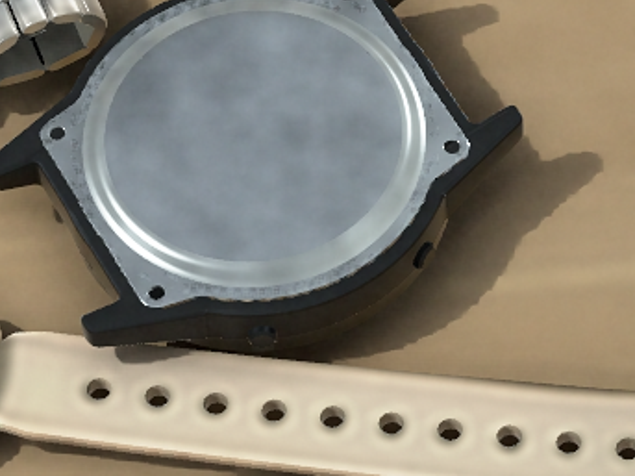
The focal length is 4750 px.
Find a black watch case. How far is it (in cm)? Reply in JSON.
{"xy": [304, 225], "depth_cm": 57.1}
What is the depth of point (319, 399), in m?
0.568
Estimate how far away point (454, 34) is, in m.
0.601
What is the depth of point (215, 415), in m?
0.568
